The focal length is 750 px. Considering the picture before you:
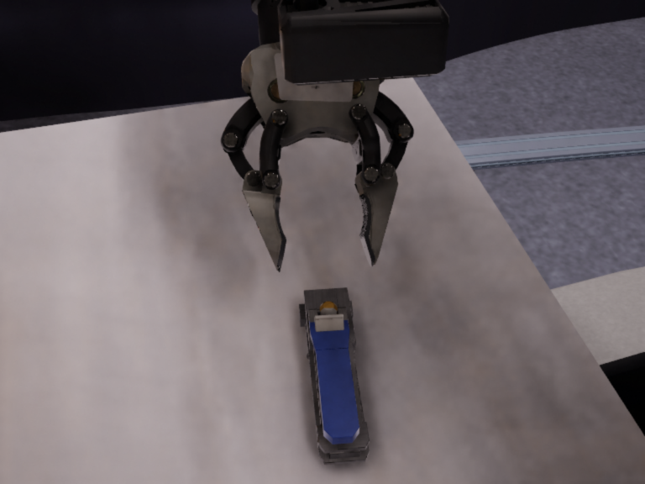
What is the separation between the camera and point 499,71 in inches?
73.34

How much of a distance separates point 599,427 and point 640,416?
47.5 cm

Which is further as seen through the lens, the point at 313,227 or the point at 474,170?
the point at 474,170

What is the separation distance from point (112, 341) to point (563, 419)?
0.856ft

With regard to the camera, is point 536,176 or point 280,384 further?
point 536,176

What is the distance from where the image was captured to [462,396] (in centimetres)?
41.7

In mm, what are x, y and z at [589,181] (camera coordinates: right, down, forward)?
(556, -125, 1556)

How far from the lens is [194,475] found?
1.250 ft

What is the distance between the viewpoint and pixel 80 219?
0.517m

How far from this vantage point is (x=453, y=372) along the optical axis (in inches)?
16.87

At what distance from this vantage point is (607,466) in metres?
0.387

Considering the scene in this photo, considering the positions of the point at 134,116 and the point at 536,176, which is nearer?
the point at 134,116

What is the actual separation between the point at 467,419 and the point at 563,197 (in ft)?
3.940

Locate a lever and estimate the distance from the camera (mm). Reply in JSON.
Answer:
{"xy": [333, 363], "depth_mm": 400}

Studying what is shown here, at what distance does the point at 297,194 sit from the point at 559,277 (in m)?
0.940

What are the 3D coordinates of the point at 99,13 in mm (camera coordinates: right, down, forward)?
(-467, -480, 1564)

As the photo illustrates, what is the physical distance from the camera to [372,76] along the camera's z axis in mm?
308

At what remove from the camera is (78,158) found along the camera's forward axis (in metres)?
0.565
